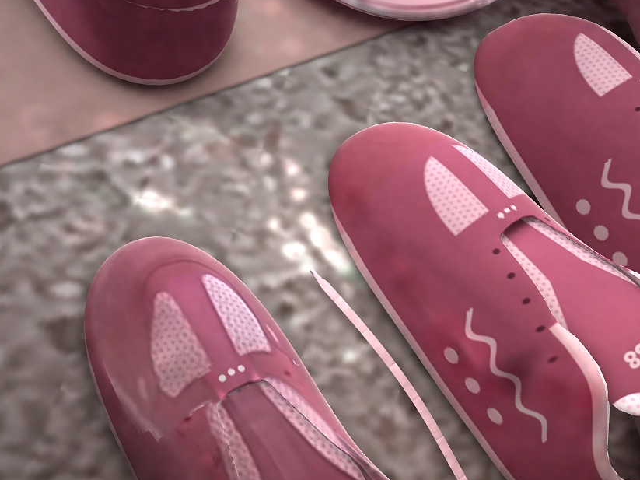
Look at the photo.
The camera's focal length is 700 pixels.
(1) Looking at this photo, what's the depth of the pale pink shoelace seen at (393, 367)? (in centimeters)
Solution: 42.0 cm
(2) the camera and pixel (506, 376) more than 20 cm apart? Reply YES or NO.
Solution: YES
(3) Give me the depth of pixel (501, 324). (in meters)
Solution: 0.374 m
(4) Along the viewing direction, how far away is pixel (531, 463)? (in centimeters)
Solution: 38.8 cm
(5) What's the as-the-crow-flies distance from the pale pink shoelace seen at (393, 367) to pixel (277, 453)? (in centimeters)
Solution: 14.0 cm
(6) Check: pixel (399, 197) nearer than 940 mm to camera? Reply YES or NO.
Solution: YES
